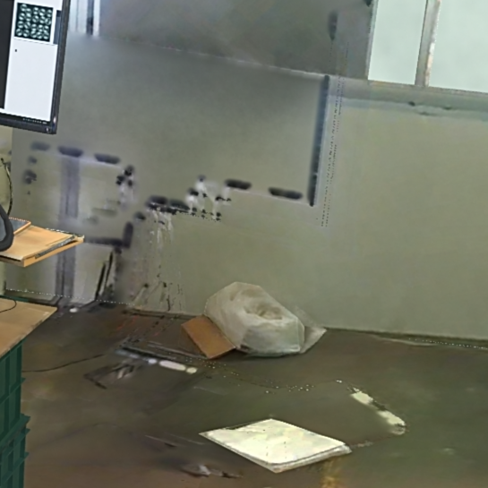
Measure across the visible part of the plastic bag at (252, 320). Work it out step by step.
True size ≈ 36.0 cm
Edge pixels: (218, 292), (291, 352)
Size in pixels = sqrt((291 - 218)^2 + (352 - 292)^2) = 94 px
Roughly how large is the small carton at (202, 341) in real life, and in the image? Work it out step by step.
True size ≈ 18.0 cm
Edge pixels: (184, 323), (217, 356)
Size in pixels = sqrt((217 - 184)^2 + (356 - 323)^2) = 47 px
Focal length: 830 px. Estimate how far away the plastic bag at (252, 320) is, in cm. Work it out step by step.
Distance from the camera = focal length * true size / size in pixels = 830 * 36.0 / 94 = 317.9 cm
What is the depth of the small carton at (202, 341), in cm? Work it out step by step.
Distance from the camera = focal length * true size / size in pixels = 830 * 18.0 / 47 = 317.9 cm
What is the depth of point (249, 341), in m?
3.107
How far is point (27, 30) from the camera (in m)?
1.771
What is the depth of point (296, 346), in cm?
313.2
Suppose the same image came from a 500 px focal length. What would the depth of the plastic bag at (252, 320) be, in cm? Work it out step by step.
Distance from the camera = focal length * true size / size in pixels = 500 * 36.0 / 94 = 191.5 cm
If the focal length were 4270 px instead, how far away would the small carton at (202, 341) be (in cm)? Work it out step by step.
Distance from the camera = focal length * true size / size in pixels = 4270 * 18.0 / 47 = 1635.3 cm
